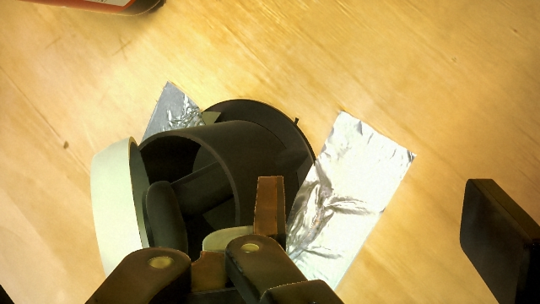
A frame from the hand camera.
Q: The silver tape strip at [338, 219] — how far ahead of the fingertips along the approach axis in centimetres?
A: I'd say 14.8 centimeters.
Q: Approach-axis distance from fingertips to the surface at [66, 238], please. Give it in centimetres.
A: 24.6 centimeters.
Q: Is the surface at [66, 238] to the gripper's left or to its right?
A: I'd say left.
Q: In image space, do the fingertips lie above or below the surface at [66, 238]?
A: In the image, the fingertips are above the surface at [66, 238].
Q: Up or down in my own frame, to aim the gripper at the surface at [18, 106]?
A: In the gripper's own frame, pointing straight at the surface at [18, 106] requires the gripper to move down.
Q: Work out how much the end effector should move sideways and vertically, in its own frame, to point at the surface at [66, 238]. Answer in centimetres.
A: It's 18.3 centimeters to the left and 14.9 centimeters down in the gripper's frame.
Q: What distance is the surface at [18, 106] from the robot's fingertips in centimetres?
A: roughly 37.3 centimeters
